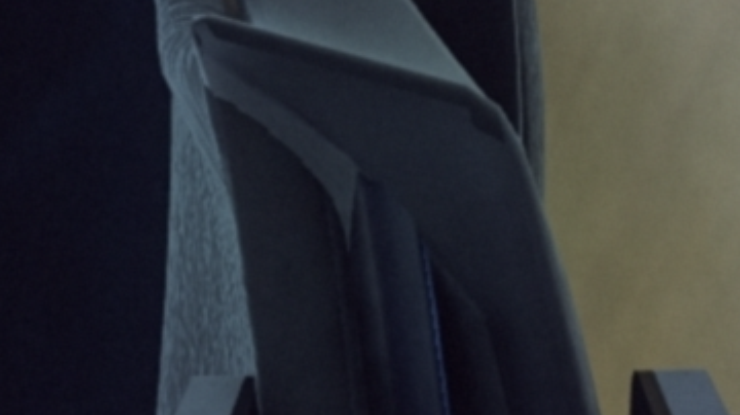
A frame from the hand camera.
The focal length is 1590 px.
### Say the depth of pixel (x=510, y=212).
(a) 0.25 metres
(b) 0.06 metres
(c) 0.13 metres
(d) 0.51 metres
c

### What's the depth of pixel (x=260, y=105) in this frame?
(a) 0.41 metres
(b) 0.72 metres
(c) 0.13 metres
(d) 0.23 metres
c

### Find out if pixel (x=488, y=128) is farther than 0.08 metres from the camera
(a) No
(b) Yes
b

